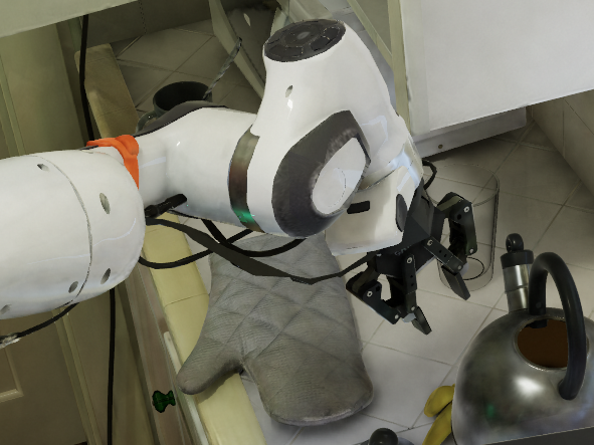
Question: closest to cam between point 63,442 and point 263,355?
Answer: point 263,355

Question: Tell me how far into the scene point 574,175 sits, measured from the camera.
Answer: around 2.10m

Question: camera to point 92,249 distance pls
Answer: around 1.10m

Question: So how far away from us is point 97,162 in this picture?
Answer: around 1.14m

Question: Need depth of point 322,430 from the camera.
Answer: around 1.77m

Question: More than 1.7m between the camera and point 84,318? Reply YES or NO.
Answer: YES

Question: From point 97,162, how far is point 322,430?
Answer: around 0.70m

